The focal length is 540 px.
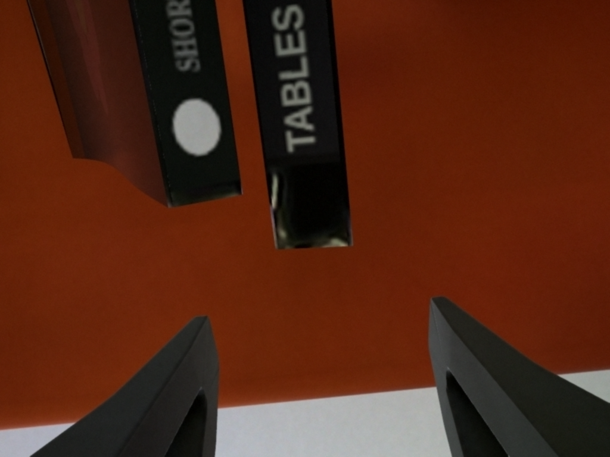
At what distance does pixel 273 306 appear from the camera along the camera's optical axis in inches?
12.83

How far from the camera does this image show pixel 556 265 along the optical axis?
32.3 centimetres

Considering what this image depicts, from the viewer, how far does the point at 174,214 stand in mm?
310

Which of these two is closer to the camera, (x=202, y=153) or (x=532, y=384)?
(x=532, y=384)

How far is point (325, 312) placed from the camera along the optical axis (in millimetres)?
328

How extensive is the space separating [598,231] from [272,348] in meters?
0.206

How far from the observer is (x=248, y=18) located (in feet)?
0.375

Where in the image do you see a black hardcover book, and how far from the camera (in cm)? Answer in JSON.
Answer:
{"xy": [301, 118], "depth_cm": 11.9}

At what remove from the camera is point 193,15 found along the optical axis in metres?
0.103

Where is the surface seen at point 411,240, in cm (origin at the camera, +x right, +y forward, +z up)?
(6.2, 31.7, -0.7)

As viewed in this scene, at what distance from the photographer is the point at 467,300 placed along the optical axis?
0.328 m

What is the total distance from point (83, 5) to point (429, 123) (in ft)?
0.655

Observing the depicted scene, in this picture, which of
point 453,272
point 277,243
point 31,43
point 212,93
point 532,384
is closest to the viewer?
point 532,384

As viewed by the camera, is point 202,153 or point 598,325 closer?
point 202,153

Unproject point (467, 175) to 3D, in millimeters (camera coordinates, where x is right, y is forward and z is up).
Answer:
(92, 307, 30)

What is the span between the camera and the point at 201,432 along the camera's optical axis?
100 millimetres

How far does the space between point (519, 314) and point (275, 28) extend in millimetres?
273

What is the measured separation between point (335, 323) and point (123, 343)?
0.428ft
